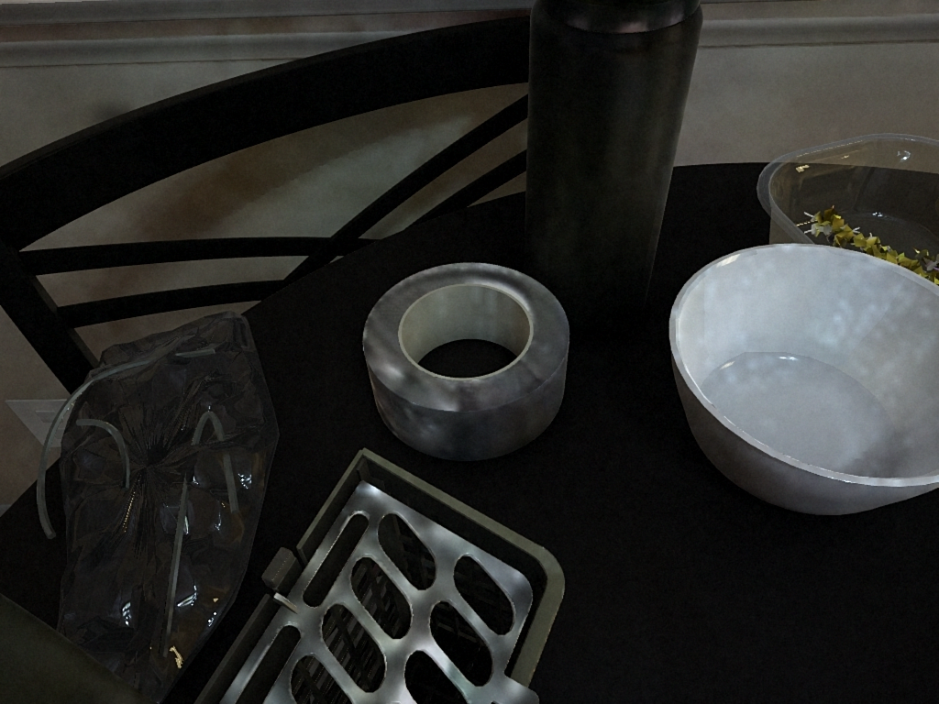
The distance from the camera to the crumpled clear bag seen at (194,463) is 15 in.
Of the tape roll seen at (487,402) and the white bowl seen at (752,335), nearest the camera position is the tape roll.
The estimated width of the tape roll seen at (487,402) is 4 in.
The chair seen at (208,114) lies at a distance from the crumpled clear bag seen at (194,463) of about 10 in.
The chair seen at (208,114) sits 20 in from the camera.
